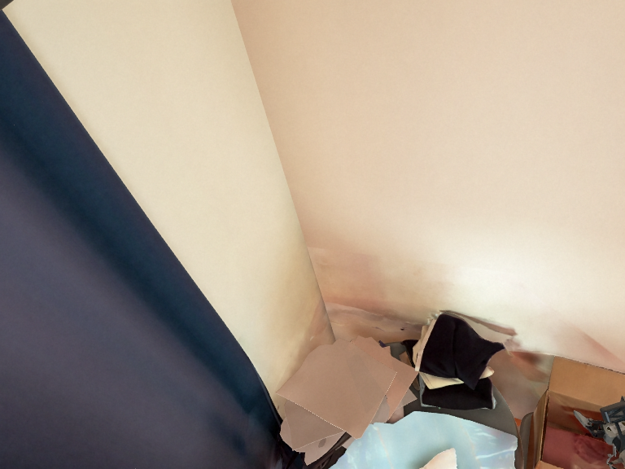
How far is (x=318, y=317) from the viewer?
2015 mm

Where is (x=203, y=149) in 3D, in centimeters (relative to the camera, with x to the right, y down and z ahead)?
(-23.2, -18.1, 104.9)

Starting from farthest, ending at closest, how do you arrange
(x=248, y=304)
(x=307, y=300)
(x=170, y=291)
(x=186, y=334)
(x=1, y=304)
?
(x=307, y=300)
(x=248, y=304)
(x=186, y=334)
(x=170, y=291)
(x=1, y=304)

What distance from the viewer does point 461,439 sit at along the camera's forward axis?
1.58 m

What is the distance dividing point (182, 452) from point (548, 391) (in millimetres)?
1199

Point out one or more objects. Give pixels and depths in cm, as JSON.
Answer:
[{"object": "cream folded garment", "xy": [428, 379], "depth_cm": 162.8}, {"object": "black folded garment", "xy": [468, 395], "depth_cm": 159.1}, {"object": "tan jagged sheet", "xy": [408, 376], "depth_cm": 170.5}, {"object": "flat tan sheet", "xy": [317, 450], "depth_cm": 160.6}, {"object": "large tan sheet", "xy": [360, 380], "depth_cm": 172.2}]

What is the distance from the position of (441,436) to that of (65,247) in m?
1.34

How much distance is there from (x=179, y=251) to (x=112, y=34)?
445 millimetres

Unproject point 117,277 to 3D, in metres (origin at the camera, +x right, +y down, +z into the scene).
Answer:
(-0.328, 0.072, 0.827)

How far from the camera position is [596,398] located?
62.09 inches

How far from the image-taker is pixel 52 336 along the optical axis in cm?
70.8

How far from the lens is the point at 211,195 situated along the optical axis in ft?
3.64

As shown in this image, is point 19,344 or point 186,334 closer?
point 19,344

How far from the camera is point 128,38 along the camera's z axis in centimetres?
79.7

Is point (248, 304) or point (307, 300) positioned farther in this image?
point (307, 300)

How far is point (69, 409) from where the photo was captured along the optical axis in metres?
0.76

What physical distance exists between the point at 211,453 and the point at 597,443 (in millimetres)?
1328

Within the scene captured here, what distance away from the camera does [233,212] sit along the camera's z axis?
121.4 cm
